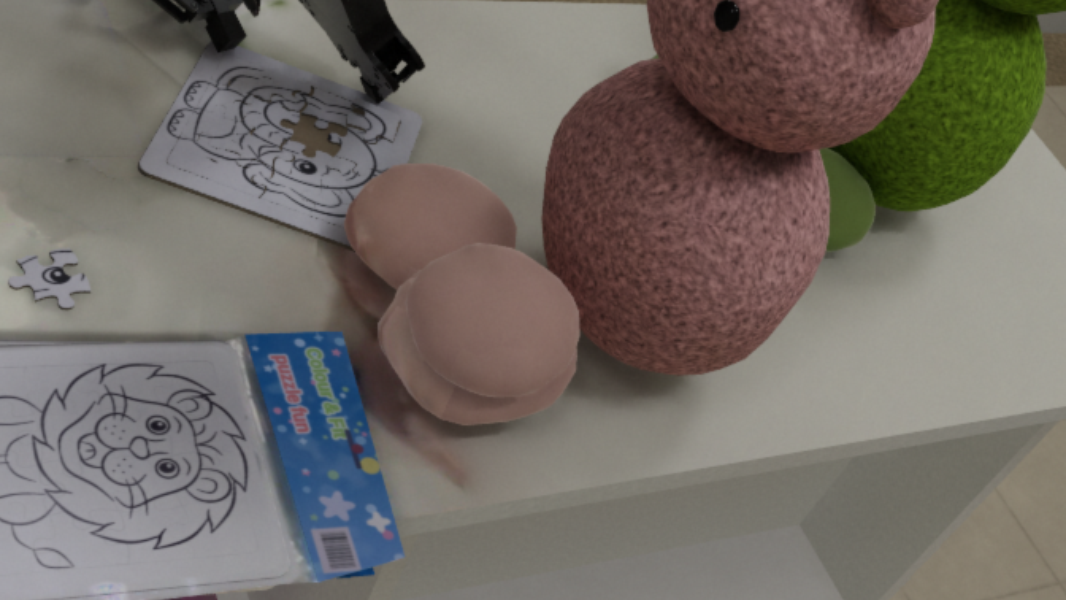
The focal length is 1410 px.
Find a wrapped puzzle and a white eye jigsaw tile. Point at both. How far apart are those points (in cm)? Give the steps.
Wrapped puzzle: at (151, 496), depth ≈ 62.2 cm
White eye jigsaw tile: at (40, 276), depth ≈ 69.5 cm
Difference across the image ≈ 12.9 cm
Depth difference = 69.5 - 62.2 = 7.3 cm
Straight-line distance = √(difference across the image² + depth difference²) = √(12.9² + 7.3²) = 14.8 cm
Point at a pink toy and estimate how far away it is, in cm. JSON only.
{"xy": [722, 118], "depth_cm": 64.1}
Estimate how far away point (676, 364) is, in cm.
72.3
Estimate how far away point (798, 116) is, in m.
0.61
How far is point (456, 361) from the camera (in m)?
0.65
